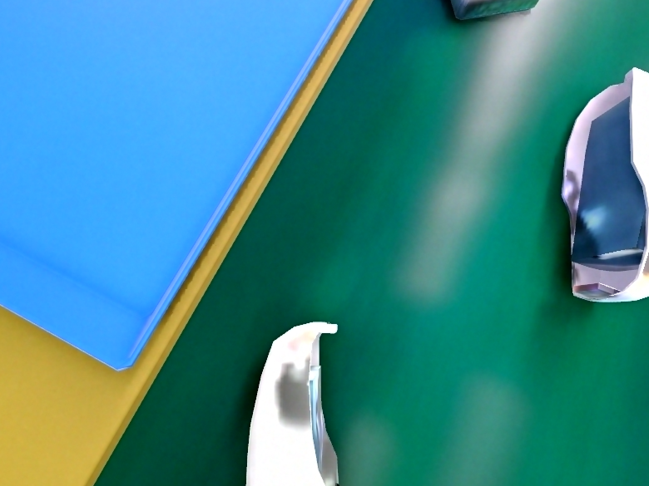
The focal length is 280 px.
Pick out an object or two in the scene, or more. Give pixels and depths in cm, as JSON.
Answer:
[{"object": "white cover", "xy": [647, 205], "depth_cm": 12.6}]

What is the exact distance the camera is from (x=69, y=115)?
0.554 ft

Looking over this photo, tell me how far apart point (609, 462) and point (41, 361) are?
275 millimetres

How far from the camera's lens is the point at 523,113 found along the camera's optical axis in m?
0.183

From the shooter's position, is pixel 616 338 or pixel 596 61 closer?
pixel 616 338

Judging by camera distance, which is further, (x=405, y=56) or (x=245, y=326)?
(x=405, y=56)

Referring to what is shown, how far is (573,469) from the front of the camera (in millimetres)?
128

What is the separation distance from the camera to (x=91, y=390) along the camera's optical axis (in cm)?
13.0

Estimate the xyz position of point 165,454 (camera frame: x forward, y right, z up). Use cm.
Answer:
(13.1, -7.5, -10.1)

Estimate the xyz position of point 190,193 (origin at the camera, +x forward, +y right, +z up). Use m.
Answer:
(0.155, -0.073, 0.027)

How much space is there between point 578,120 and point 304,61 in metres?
0.174

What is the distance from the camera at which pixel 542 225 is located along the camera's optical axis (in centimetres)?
16.2

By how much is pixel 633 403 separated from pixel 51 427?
0.278 metres

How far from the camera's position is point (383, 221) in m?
0.163

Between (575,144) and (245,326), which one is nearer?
(245,326)

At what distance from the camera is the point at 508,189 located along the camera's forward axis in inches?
6.62

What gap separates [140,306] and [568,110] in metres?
0.277

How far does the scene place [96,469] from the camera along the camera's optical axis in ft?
0.408
